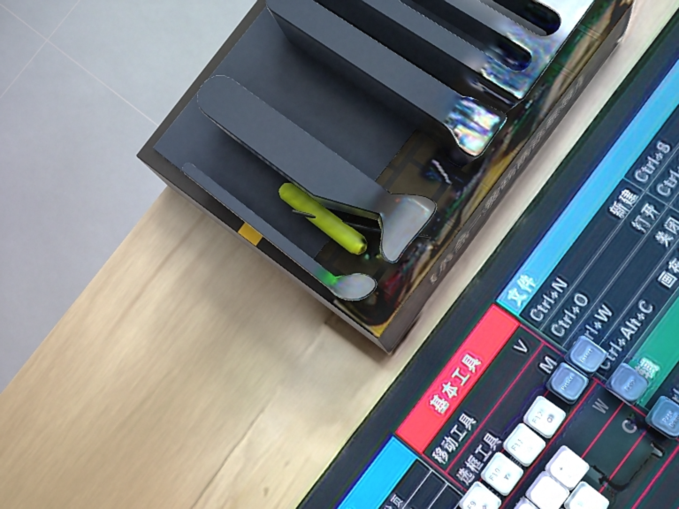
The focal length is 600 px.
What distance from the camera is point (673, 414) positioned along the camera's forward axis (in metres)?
0.314

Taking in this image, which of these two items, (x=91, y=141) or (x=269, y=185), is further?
(x=91, y=141)

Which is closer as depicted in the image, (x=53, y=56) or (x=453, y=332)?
(x=453, y=332)

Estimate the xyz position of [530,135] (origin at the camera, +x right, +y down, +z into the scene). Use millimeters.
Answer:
(103, -64, 325)

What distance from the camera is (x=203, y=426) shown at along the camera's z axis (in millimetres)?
373

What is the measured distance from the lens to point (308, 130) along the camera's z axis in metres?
0.348

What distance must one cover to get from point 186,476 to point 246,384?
0.066 metres

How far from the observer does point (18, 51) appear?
4.529 feet

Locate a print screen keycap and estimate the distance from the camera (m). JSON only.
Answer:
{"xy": [566, 385], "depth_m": 0.326}

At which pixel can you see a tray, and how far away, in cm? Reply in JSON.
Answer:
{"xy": [259, 145], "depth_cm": 31.2}

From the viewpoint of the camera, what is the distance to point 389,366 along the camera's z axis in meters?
0.359

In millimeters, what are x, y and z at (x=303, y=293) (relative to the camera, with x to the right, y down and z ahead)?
(-22, 25, 376)

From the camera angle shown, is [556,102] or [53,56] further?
[53,56]

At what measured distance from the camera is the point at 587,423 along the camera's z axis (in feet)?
1.085

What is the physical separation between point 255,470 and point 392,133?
21.5cm

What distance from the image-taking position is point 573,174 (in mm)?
356

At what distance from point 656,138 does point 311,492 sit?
0.288 m

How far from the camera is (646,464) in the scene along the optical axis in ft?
1.056

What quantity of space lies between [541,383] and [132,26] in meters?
1.284
